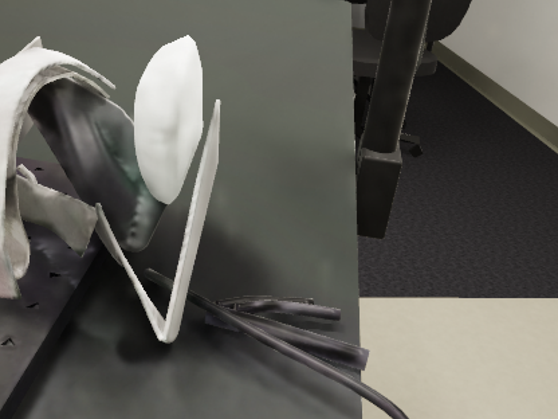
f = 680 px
1. how far is it pixel (x=364, y=418) to pixel (x=262, y=312)
I need it in centimeters. Roughly is fine.
138 cm.
2. How far off is pixel (x=311, y=367) from whoever took this picture (centimeters)? Roughly is fine.
29 cm.
3. Please report the distance between the lens and pixel (x=30, y=332). I need it in centimeters. Roughly is fine.
28 cm.
4. Which is more close to camera, pixel (x=262, y=312) or pixel (x=158, y=2)?
Pixel (x=262, y=312).
5. Next: pixel (x=364, y=418) or pixel (x=298, y=116), which is closer to the camera?
Pixel (x=298, y=116).
6. How far is pixel (x=369, y=180) from me, looking through this camera (centimeters)? Roughly is fine.
51 cm.
7. What is the direct line distance between pixel (x=30, y=332) and pixel (x=311, y=367) (centimeters)? Roughly is fine.
12 cm.
8. What is the direct line distance between pixel (x=298, y=116) and pixel (x=158, y=2) (centimeters)? Roughly is fine.
40 cm.
